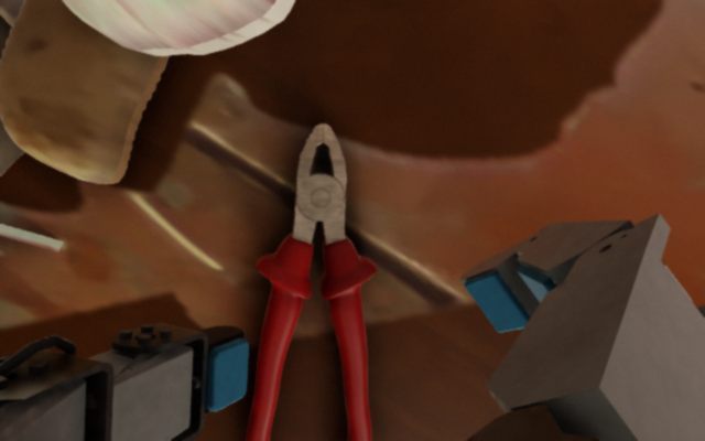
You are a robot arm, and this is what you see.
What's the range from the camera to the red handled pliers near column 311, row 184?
The camera's distance to the red handled pliers near column 311, row 184 comes out to 21.4 cm.
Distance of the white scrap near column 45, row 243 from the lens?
The camera sees the white scrap near column 45, row 243 at a depth of 22.1 cm.
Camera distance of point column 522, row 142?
Point column 522, row 142 sits 24.6 cm from the camera.
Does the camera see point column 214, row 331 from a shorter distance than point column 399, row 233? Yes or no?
Yes.
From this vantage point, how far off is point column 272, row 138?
In camera coordinates, point column 272, row 138 has a depth of 23.0 cm.
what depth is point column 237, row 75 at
From the viewpoint of this photo, point column 237, row 75 is 22.4 cm away.
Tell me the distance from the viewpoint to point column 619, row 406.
The camera's distance to point column 619, row 406 comes out to 6.0 cm.
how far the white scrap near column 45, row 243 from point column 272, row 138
The distance from the white scrap near column 45, row 243 to point column 272, row 138 is 11.3 cm.
